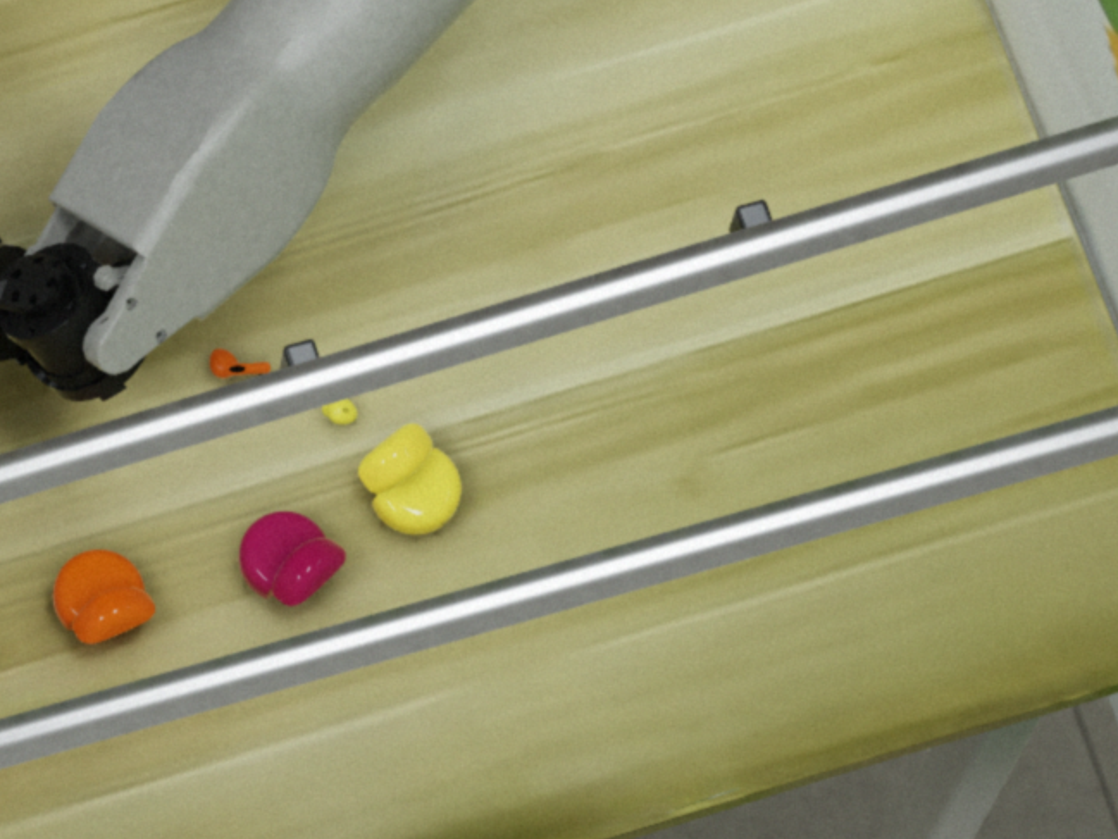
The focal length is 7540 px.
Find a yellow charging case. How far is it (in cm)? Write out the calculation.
Location: (402, 464)
Endpoints: (379, 446), (444, 523)
Size in the image = √((444 − 379)² + (523 − 446)²) = 101 px
Real size ≈ 5.5 cm
Distance from the camera = focal length × real size ÷ size in the image = 7540 × 5.5 ÷ 101 = 410.6 cm
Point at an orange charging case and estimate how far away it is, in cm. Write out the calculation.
Location: (99, 607)
Endpoints: (56, 615), (139, 574)
Size in the image = √((139 − 56)² + (615 − 574)²) = 93 px
Real size ≈ 5.0 cm
Distance from the camera = focal length × real size ÷ size in the image = 7540 × 5.0 ÷ 93 = 405.4 cm
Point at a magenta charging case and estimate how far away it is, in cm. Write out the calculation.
Location: (286, 538)
Endpoints: (253, 589), (316, 525)
Size in the image = √((316 − 253)² + (589 − 525)²) = 90 px
Real size ≈ 4.9 cm
Distance from the camera = focal length × real size ÷ size in the image = 7540 × 4.9 ÷ 90 = 410.5 cm
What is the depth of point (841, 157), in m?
4.188
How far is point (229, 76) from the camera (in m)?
3.958
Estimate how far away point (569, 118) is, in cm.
419.0
